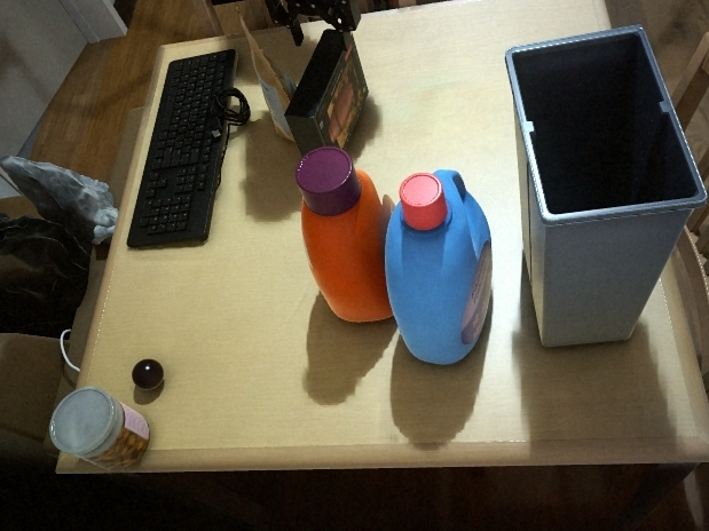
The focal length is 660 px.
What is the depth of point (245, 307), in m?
1.04
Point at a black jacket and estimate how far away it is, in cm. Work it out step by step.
Position in the image: (23, 287)
Edge pixels: (1, 326), (34, 217)
Apparent size = sqrt((34 - 1)^2 + (326 - 217)^2) = 114 px
Actual size: about 21.6 cm
Distance = focal length * actual size / apparent size = 660 * 21.6 / 114 = 125.1 cm
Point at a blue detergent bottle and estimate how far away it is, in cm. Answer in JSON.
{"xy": [439, 261], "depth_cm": 74.6}
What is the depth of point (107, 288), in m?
1.11
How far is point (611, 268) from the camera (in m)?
0.70
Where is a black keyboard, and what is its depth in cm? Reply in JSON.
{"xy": [183, 176], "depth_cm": 118.2}
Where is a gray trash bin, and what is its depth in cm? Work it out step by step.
Position in the image: (613, 94)
Edge pixels: (583, 34), (634, 328)
Apparent size = sqrt((634 - 583)^2 + (328 - 34)^2) = 298 px
Actual size: about 36.7 cm
Distance = focal length * actual size / apparent size = 660 * 36.7 / 298 = 81.3 cm
